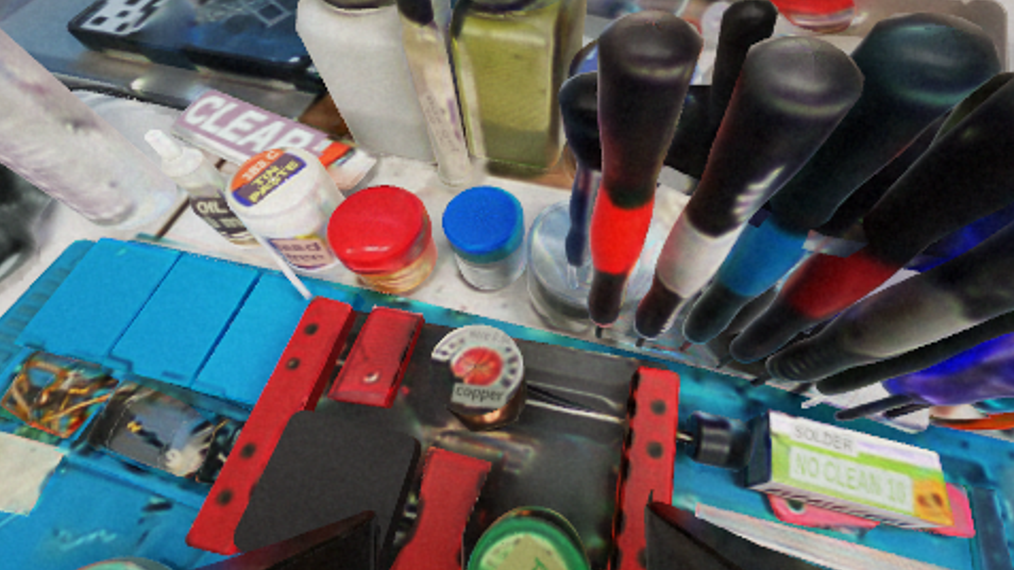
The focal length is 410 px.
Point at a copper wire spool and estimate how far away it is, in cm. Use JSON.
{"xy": [494, 398], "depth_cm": 11.2}
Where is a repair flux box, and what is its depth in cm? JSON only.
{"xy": [813, 479], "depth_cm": 11.9}
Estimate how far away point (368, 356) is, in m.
0.138
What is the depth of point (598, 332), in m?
0.153
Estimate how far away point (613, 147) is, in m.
0.075
